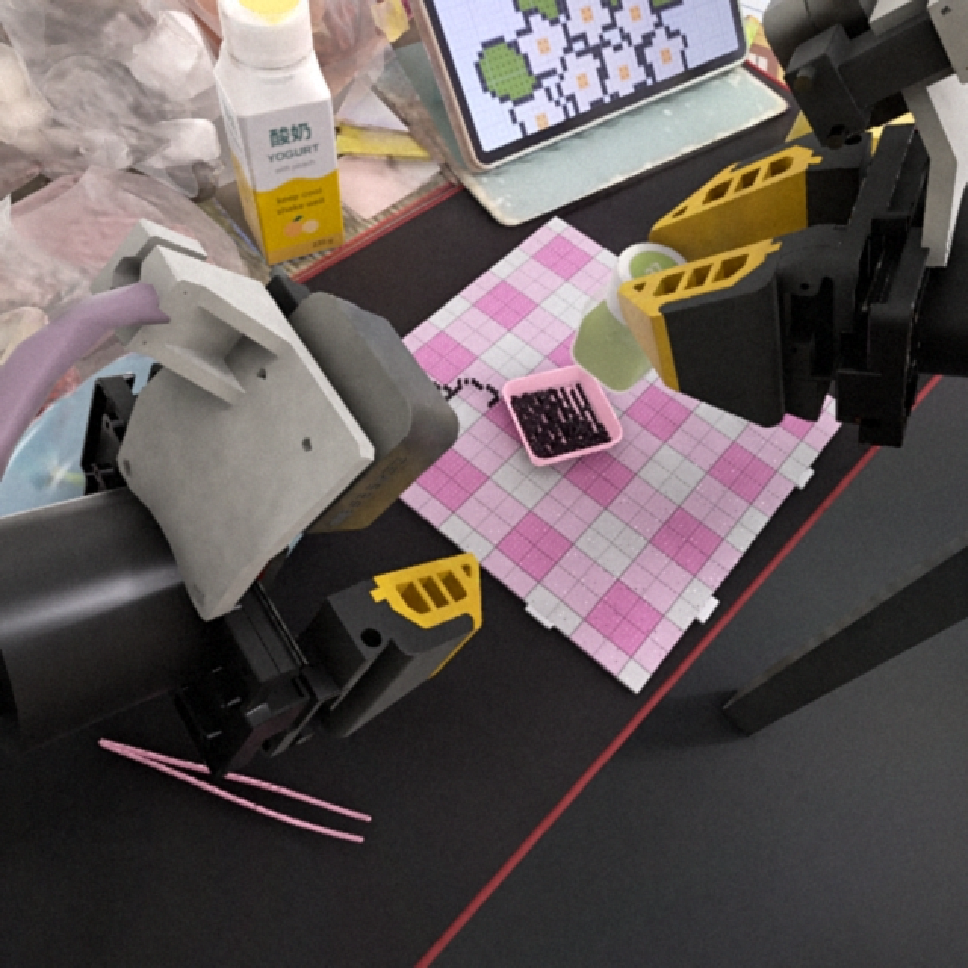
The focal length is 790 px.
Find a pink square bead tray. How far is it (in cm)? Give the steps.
Pixel: (570, 377)
Edges: (515, 425), (607, 400)
Apparent span = √((607 − 515)² + (425 − 400)²) = 95 px
Actual span ≈ 5.0 cm
Depth = focal length × actual span / apparent span = 790 × 5.0 / 95 = 41.6 cm
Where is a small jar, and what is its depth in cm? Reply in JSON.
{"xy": [596, 324], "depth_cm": 30.7}
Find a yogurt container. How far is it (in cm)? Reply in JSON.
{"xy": [285, 141], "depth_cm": 39.7}
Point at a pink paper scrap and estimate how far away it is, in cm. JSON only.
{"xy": [375, 188], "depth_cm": 49.8}
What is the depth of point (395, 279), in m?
0.46
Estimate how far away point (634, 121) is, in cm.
54.5
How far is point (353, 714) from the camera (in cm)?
23.7
